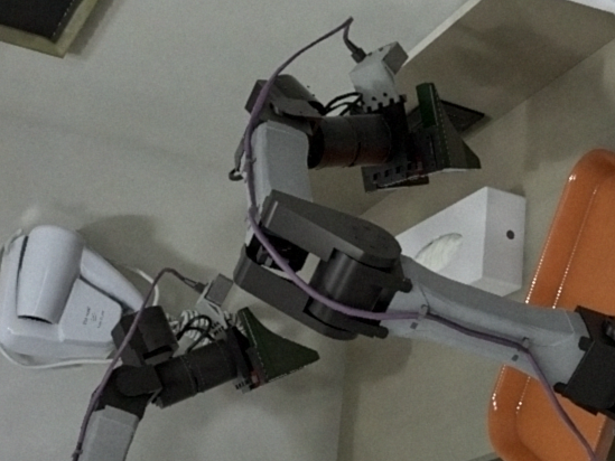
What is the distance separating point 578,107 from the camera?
5.355 feet

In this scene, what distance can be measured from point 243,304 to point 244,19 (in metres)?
0.55

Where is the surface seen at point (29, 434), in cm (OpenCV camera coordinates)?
(-37.4, 27.5, 186.4)

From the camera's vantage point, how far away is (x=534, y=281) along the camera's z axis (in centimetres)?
157.2

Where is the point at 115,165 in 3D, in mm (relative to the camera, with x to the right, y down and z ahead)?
(-290, -101, 2037)

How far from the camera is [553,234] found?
1.56 metres

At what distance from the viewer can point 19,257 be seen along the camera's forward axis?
1876mm

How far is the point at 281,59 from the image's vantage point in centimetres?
175.3

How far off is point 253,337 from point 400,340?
303 mm

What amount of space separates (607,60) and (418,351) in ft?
1.72

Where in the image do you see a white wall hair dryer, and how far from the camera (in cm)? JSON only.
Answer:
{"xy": [59, 253], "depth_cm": 184.8}

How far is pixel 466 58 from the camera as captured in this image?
167.6 cm

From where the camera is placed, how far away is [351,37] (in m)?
1.68

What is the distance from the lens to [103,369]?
193.4 cm
